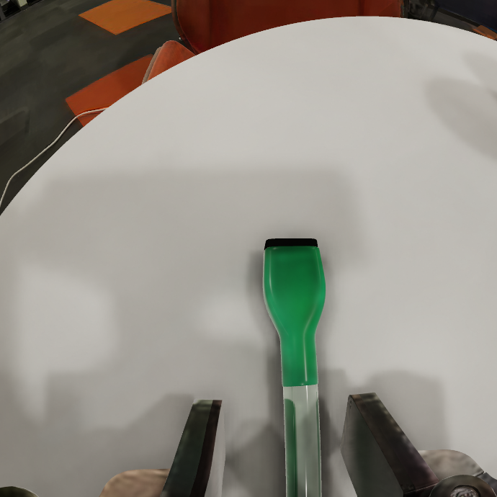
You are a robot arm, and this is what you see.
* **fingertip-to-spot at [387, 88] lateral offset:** 76mm to the right
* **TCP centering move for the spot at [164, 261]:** 41mm to the left / 40mm up
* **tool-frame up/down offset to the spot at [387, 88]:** 138mm up
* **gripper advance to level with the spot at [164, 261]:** 40mm
